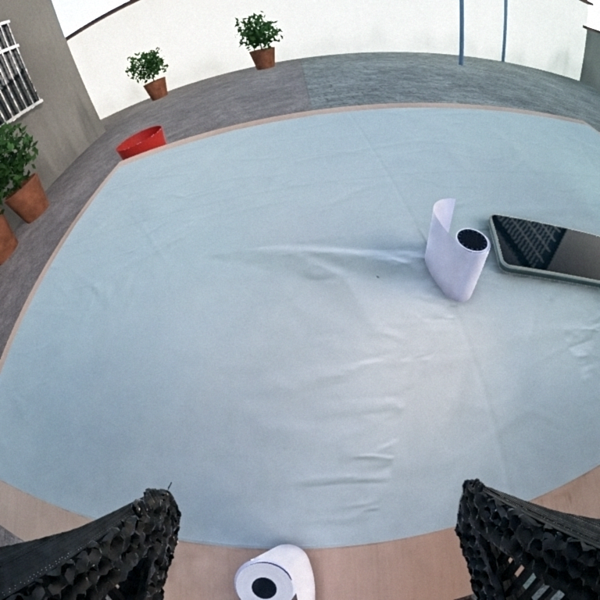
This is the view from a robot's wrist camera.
The white paper roll located at (467, 256) — depth? [centimetres] A rough figure will do. Reply in plain English.
Looks like 19 centimetres.
The white paper roll located at (467, 256) — how much sideways and how much up or down to line up? [centimetres] A rough figure will do. Reply in plain English.
It needs 11 centimetres to the right and 7 centimetres up.
Would moving the gripper 7.9 centimetres in its pointing direction leave it still before the black phone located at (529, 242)?
Yes
In gripper-forward terms, how far away is the surface at (551, 377) from the tips? [centimetres] A rough figure will do. Reply in plain English.
Approx. 10 centimetres.
Given the wrist camera frame, should the end effector be moved up or down to point directly at the black phone? Reply in plain English.
Go up to aim at the black phone.
Whether the black phone is to the gripper's right.
Yes
Test item: indicate whether the surface at (39, 313) is located left or right of the gripper. Reply in plain English.
Left, judging by the image.
teleop check: sideways distance from claw to the surface at (28, 338)? [centimetres] A rough figure will do. Reply in plain English.
Best guess: 36 centimetres to the left.
